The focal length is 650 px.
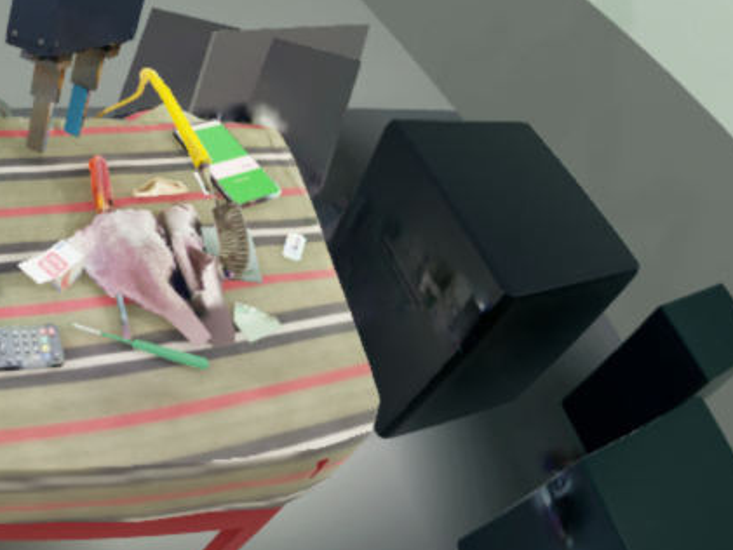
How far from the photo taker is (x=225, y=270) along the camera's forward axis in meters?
0.67

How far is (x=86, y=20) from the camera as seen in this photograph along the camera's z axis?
0.45 metres

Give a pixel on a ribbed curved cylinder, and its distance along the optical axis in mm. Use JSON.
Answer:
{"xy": [230, 258], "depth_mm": 668}

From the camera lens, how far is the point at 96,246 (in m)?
0.65

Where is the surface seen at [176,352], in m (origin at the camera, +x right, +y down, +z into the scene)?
(-0.181, 0.078, 0.608)

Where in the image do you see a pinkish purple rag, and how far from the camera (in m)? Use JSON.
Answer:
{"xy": [155, 239], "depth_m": 0.665}

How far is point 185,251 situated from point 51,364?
7.58 inches

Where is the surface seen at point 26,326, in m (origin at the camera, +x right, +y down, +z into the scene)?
(-0.315, 0.057, 0.552)

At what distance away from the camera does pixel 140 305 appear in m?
0.62

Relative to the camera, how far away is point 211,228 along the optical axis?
737mm

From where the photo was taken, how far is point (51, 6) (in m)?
0.40

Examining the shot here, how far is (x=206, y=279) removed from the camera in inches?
26.03

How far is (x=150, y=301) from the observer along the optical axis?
2.049 feet
